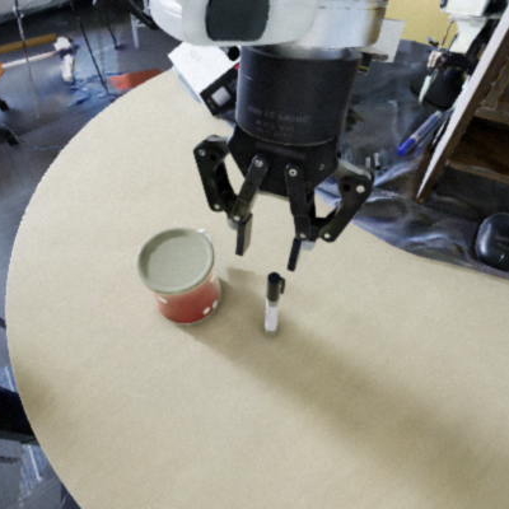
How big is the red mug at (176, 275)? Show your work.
Actual span ≈ 12.8 cm
Edge pixels: (169, 228), (185, 324)
Span in the image = sqrt((185 - 169)^2 + (324 - 228)^2) = 97 px
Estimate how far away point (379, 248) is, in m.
0.52
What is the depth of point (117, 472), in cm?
38.9
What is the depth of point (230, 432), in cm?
40.3
